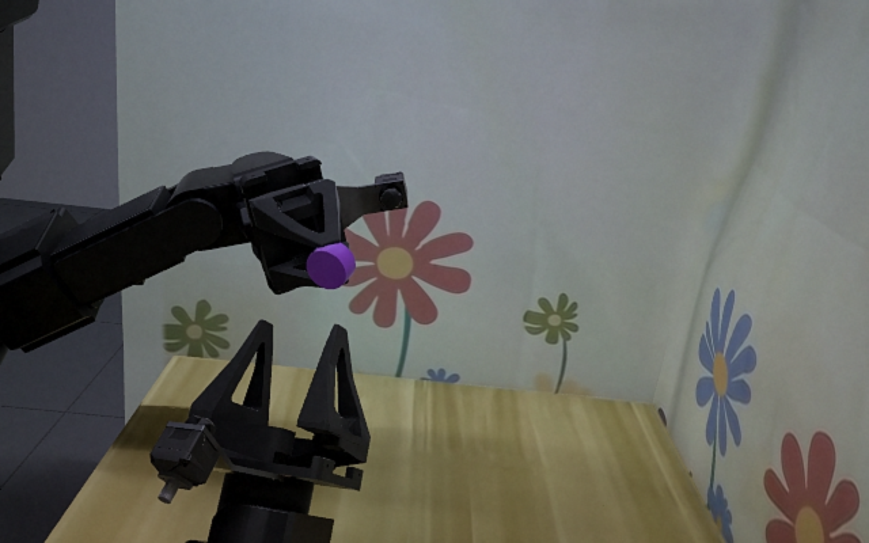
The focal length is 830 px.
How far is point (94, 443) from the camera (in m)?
2.133
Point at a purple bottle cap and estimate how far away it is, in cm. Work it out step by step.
Pixel: (327, 276)
Opposite edges: (314, 282), (348, 248)
Size in pixels = √((348 − 314)² + (282 − 248)²) = 48 px
Physical size ≈ 3.5 cm
Depth = focal length × physical size ÷ size in pixels = 830 × 3.5 ÷ 48 = 60.5 cm
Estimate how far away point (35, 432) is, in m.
2.150
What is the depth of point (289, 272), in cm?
63.2
